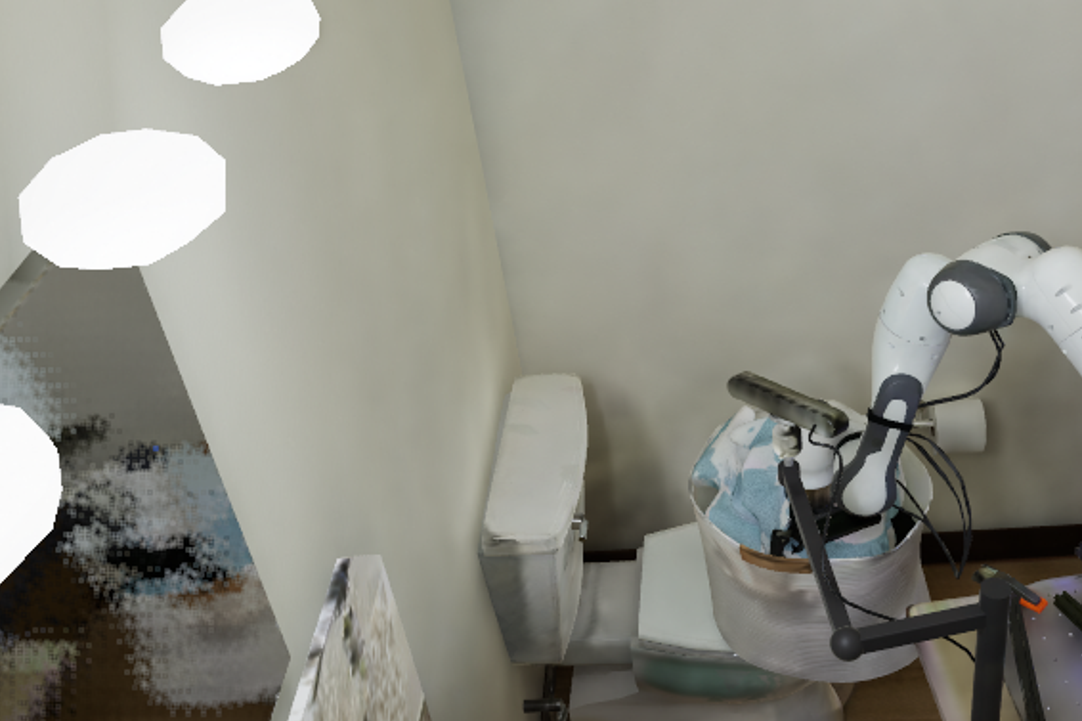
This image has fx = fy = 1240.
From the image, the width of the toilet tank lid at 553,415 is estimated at 0.17 m.
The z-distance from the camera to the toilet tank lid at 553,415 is 2.43 m.
